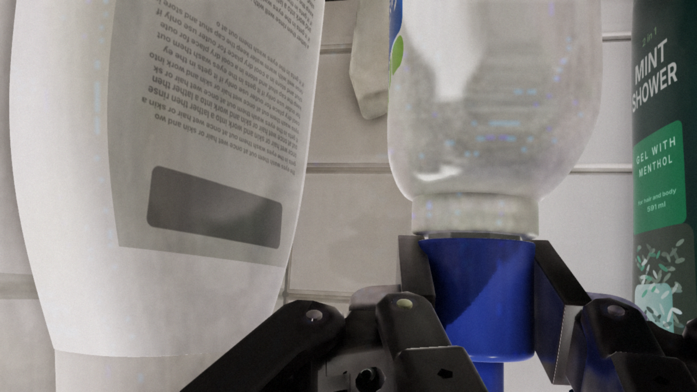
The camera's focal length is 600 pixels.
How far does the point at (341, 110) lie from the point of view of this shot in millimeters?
355 millimeters
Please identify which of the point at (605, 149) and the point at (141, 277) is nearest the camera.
the point at (141, 277)
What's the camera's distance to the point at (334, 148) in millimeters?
352 millimeters
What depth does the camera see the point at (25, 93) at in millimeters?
123 millimeters
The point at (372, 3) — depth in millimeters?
311 millimeters
